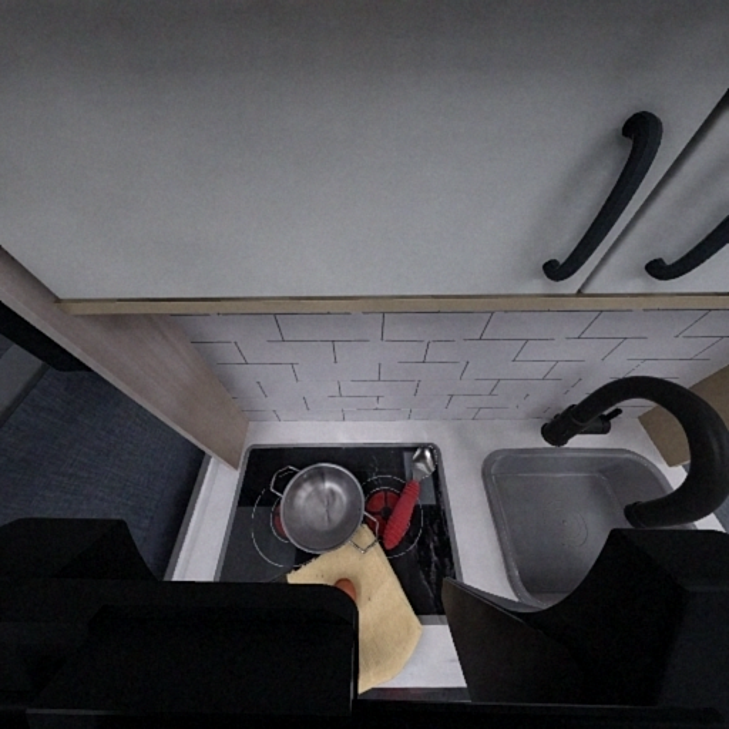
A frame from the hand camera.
> Where along the depth axis is the metal pot @ (x=322, y=513), counting from the camera?
354 millimetres
> how far away is the spoon @ (x=423, y=460) from the camera in this shot
390 millimetres
> distance camera pixel (x=368, y=491)
369 millimetres
> how far away is pixel (x=151, y=111) from the camera in this shot
95 millimetres
